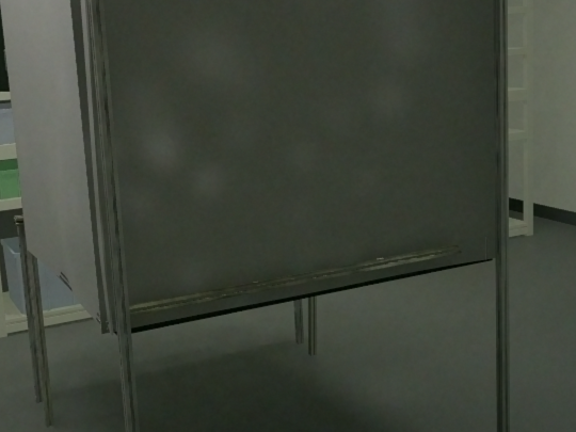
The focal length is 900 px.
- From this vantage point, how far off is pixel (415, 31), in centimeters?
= 260
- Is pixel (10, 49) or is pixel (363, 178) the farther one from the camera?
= pixel (10, 49)
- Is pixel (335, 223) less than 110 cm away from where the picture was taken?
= No.
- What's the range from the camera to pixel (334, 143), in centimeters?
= 255
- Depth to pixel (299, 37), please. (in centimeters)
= 244
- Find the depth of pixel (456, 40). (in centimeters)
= 266
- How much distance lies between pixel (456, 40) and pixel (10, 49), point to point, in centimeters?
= 150
